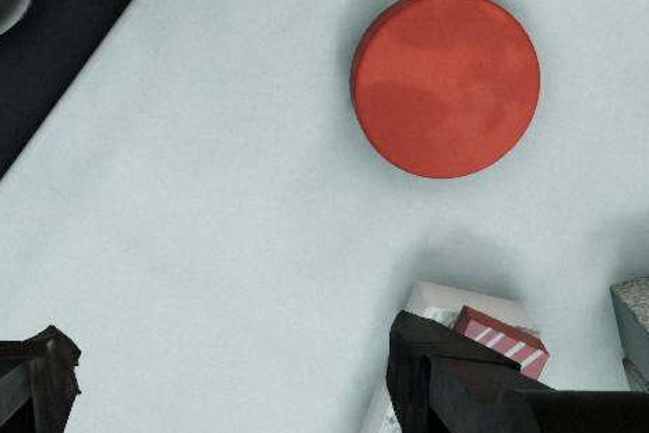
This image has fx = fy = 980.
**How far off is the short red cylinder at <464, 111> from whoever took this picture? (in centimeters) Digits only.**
26.4

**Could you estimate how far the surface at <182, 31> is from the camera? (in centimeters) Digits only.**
27.5

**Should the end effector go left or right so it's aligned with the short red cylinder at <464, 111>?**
right

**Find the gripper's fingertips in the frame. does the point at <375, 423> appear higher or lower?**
Lower

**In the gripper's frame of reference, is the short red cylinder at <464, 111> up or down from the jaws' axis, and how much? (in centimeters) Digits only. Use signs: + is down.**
-3.2

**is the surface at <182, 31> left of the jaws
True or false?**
True

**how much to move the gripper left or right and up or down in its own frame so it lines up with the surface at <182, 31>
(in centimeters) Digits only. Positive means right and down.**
-1.7, -5.1

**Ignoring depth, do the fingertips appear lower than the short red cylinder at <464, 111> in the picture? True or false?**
True

